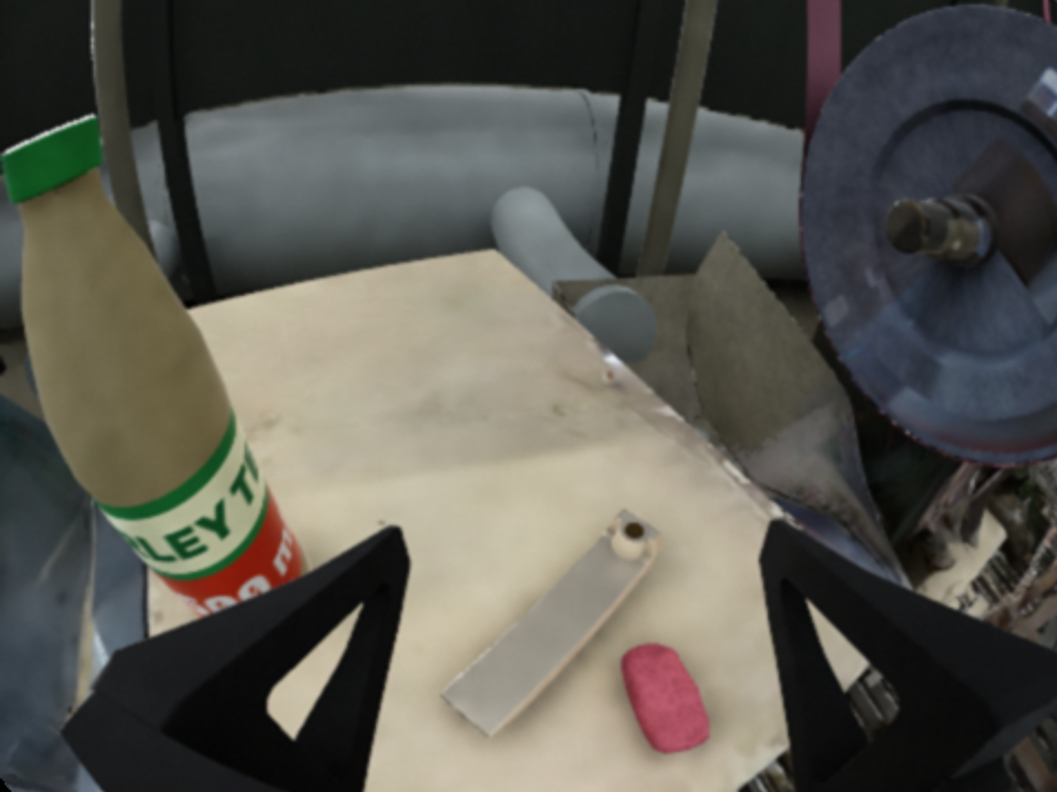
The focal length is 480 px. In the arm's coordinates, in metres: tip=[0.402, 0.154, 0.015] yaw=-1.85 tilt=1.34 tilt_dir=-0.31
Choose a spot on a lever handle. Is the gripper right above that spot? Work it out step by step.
Lever handle: at (479, 690)
Spot straight below the gripper: (550, 672)
Offset right in the picture ≈ -0.028 m
Offset up in the picture ≈ -0.011 m
Picture right, in the arm's axes = (cos(yaw), sin(yaw)) = (cos(-1.85), sin(-1.85)) = (-0.276, -0.961)
Picture up, in the arm's axes = (-sin(yaw), cos(yaw)) = (0.961, -0.276)
Move = offset right * picture right + offset up * picture up = -0.028 * (-0.276, -0.961) + (-0.011) * (0.961, -0.276) = (-0.003, 0.030) m
Target = tip + move = (0.402, 0.154) + (-0.003, 0.030) = (0.399, 0.184) m
Distance to move = sqrt((-0.003)^2 + 0.030^2) = 0.030 m
Lined up (within 0.02 m)? 0.030 >= 0.02, so no
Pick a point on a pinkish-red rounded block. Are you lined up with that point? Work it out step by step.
Pinkish-red rounded block: at (668, 706)
Spot straight below the gripper: (550, 672)
Offset right in the picture ≈ 0.050 m
Offset up in the picture ≈ -0.013 m
Picture right, in the arm's axes = (cos(yaw), sin(yaw)) = (cos(-1.85), sin(-1.85)) = (-0.276, -0.961)
Picture up, in the arm's axes = (-sin(yaw), cos(yaw)) = (0.961, -0.276)
Move = offset right * picture right + offset up * picture up = 0.050 * (-0.276, -0.961) + (-0.013) * (0.961, -0.276) = (-0.026, -0.044) m
Target = tip + move = (0.402, 0.154) + (-0.026, -0.044) = (0.376, 0.110) m
Distance to move = sqrt((-0.026)^2 + (-0.044)^2) = 0.051 m
Lined up (within 0.02 m)? 0.051 >= 0.02, so no
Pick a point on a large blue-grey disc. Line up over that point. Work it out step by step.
Large blue-grey disc: at (1033, 245)
Spot straight below the gripper: (550, 672)
Offset right in the picture ≈ 0.273 m
Offset up in the picture ≈ 0.151 m
Picture right, in the arm's axes = (cos(yaw), sin(yaw)) = (cos(-1.85), sin(-1.85)) = (-0.276, -0.961)
Picture up, in the arm's axes = (-sin(yaw), cos(yaw)) = (0.961, -0.276)
Move = offset right * picture right + offset up * picture up = 0.273 * (-0.276, -0.961) + 0.151 * (0.961, -0.276) = (0.070, -0.304) m
Target = tip + move = (0.402, 0.154) + (0.070, -0.304) = (0.472, -0.150) m
Distance to move = sqrt(0.070^2 + (-0.304)^2) = 0.312 m
Already lined up (within 0.02 m)? 0.312 >= 0.02, so no
